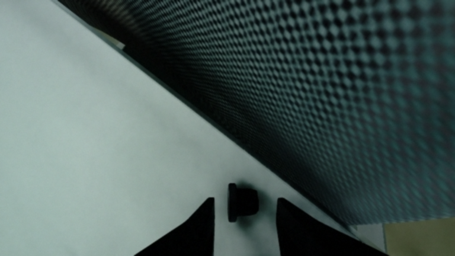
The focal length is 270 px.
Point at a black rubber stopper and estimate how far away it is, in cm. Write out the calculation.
Pixel: (244, 200)
Edges: (227, 202), (258, 202)
Size in pixels = 258 - 227 = 31 px
Physical size ≈ 1.5 cm
Depth = focal length × physical size / size in pixels = 270 × 1.5 / 31 = 13.1 cm
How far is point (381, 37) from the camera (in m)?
0.064
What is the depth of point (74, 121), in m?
0.175
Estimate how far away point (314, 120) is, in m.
0.107
